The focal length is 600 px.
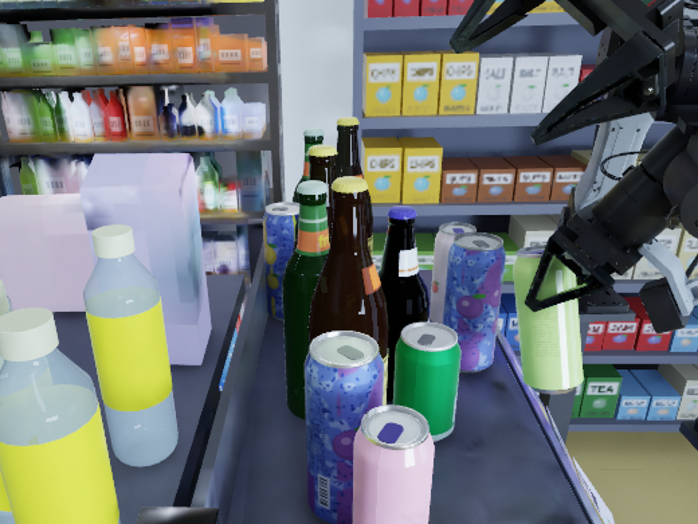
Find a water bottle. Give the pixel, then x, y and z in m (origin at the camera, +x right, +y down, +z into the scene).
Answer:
(133,336), at (-0.195, 0.068, 0.529)

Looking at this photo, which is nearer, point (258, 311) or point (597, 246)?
point (597, 246)

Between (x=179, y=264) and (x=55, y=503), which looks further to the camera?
(x=179, y=264)

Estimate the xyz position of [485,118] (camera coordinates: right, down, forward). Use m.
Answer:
(0.438, -0.461, 2.036)

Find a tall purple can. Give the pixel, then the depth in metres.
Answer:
[469, 282], 0.719 metres

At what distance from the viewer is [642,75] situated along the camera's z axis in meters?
0.377

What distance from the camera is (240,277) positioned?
105.0 cm

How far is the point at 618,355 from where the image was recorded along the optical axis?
7.845 feet

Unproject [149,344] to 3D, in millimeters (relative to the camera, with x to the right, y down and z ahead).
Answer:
(-185, 77, 543)

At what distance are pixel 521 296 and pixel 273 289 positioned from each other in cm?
38.0

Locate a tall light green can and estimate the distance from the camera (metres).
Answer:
(553, 360), 0.613 metres

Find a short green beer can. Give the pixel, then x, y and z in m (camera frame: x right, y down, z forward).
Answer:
(436,393), at (0.087, 0.132, 0.608)

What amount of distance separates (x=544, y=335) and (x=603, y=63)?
30.2 centimetres

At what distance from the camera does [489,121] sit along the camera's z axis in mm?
2040

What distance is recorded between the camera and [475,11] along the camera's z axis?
0.438m

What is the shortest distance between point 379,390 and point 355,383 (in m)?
0.029

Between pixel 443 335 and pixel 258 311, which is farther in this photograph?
pixel 258 311

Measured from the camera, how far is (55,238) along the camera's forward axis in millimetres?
855

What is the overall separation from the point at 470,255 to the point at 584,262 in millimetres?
172

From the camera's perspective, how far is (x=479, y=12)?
437 mm

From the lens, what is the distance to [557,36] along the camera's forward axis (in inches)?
90.51
